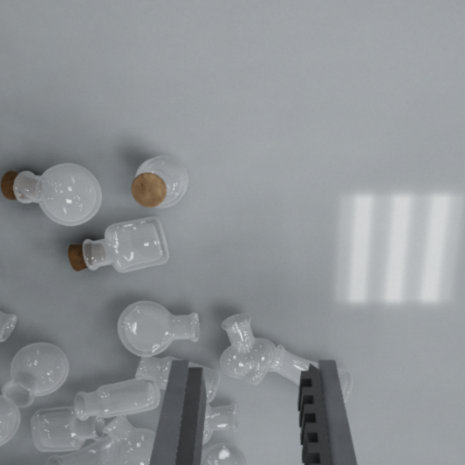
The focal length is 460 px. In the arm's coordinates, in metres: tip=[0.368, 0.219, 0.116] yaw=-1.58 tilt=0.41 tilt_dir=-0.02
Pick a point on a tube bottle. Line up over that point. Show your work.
Tube bottle: at (129, 393)
Spot straight below the gripper: (254, 287)
Offset right in the picture ~ -0.044 m
Offset up in the picture ~ -0.035 m
Picture right, in the arm's axes = (cos(yaw), sin(yaw)) = (cos(-1.58), sin(-1.58)) = (-0.009, -1.000)
Picture up, in the arm's axes = (-sin(yaw), cos(yaw)) = (1.000, -0.009)
Move = offset right * picture right + offset up * picture up = -0.044 * (-0.009, -1.000) + (-0.035) * (1.000, -0.009) = (-0.035, 0.044) m
Target = tip + move = (0.368, 0.219) + (-0.035, 0.044) = (0.333, 0.263) m
Length of the move = sqrt((-0.035)**2 + 0.044**2) = 0.056 m
Already lined up (within 0.02 m)? 0.056 >= 0.02, so no
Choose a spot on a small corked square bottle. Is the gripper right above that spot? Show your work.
Small corked square bottle: at (123, 252)
Spot straight below the gripper: (254, 287)
Offset right in the picture ~ -0.041 m
Offset up in the picture ~ 0.016 m
Picture right, in the arm's axes = (cos(yaw), sin(yaw)) = (cos(-1.58), sin(-1.58)) = (-0.009, -1.000)
Picture up, in the arm's axes = (-sin(yaw), cos(yaw)) = (1.000, -0.009)
Move = offset right * picture right + offset up * picture up = -0.041 * (-0.009, -1.000) + 0.016 * (1.000, -0.009) = (0.016, 0.041) m
Target = tip + move = (0.368, 0.219) + (0.016, 0.041) = (0.384, 0.260) m
Length of the move = sqrt(0.016**2 + 0.041**2) = 0.044 m
Lined up (within 0.02 m)? 0.044 >= 0.02, so no
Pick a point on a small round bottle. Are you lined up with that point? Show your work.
Small round bottle: at (31, 367)
Spot straight below the gripper: (254, 287)
Offset right in the picture ~ -0.073 m
Offset up in the picture ~ -0.022 m
Picture right, in the arm's axes = (cos(yaw), sin(yaw)) = (cos(-1.58), sin(-1.58)) = (-0.009, -1.000)
Picture up, in the arm's axes = (-sin(yaw), cos(yaw)) = (1.000, -0.009)
Move = offset right * picture right + offset up * picture up = -0.073 * (-0.009, -1.000) + (-0.022) * (1.000, -0.009) = (-0.021, 0.073) m
Target = tip + move = (0.368, 0.219) + (-0.021, 0.073) = (0.347, 0.292) m
Length of the move = sqrt((-0.021)**2 + 0.073**2) = 0.076 m
Lined up (within 0.02 m)? 0.076 >= 0.02, so no
